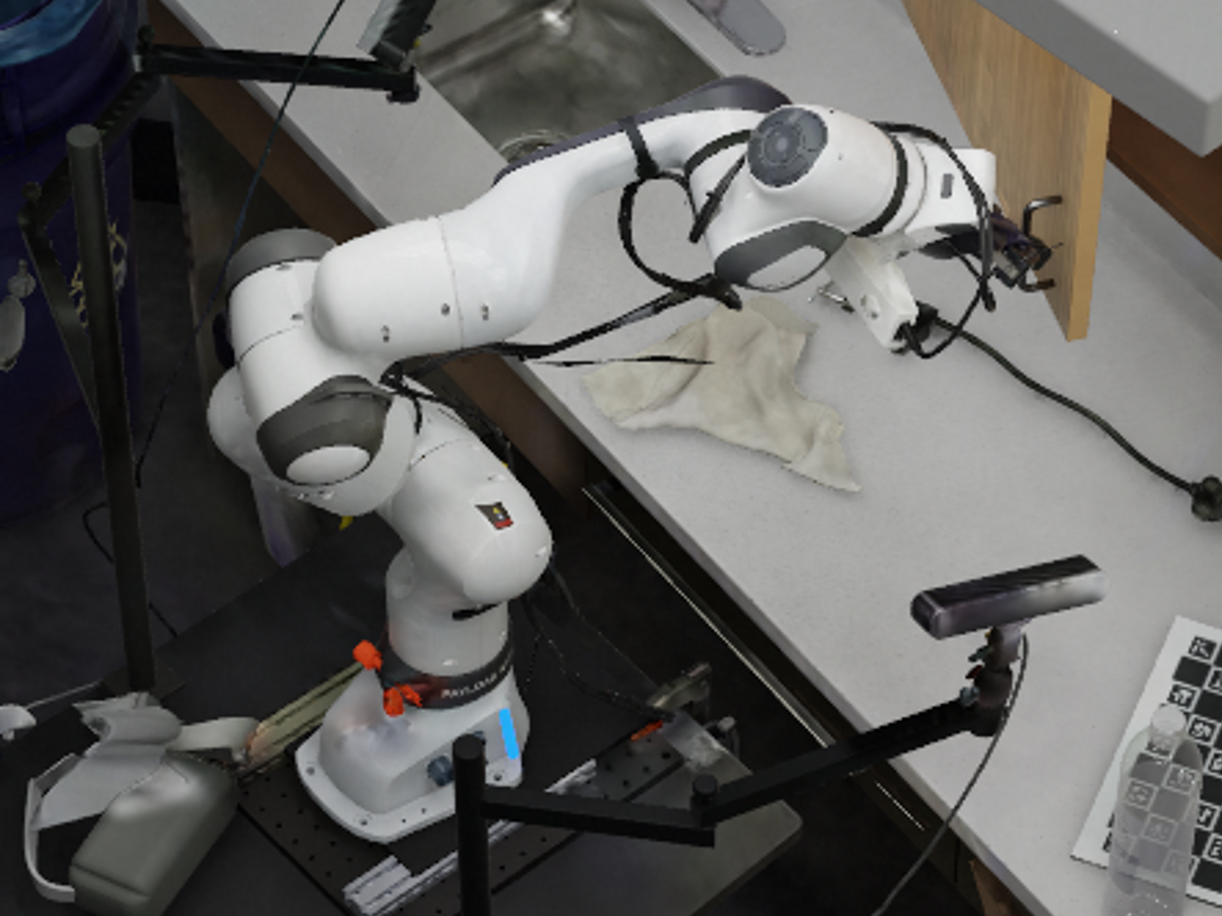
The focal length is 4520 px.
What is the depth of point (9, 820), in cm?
423.6
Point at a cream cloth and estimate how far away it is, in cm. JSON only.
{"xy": [743, 376], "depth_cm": 449.2}
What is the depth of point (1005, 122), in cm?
394.0
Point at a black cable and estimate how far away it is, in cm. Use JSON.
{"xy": [1212, 492], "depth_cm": 439.4}
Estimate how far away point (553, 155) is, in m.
3.699
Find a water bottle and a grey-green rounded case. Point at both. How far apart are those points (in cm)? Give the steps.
Water bottle: pixel (1140, 898), depth ~ 400.6 cm
Grey-green rounded case: pixel (139, 878), depth ~ 409.8 cm
Gap across the image ~ 89.9 cm
Depth gap = 409.8 - 400.6 = 9.2 cm
Distance = sqrt(gap across the image**2 + depth gap**2) = sqrt(89.9**2 + 9.2**2) = 90.4 cm
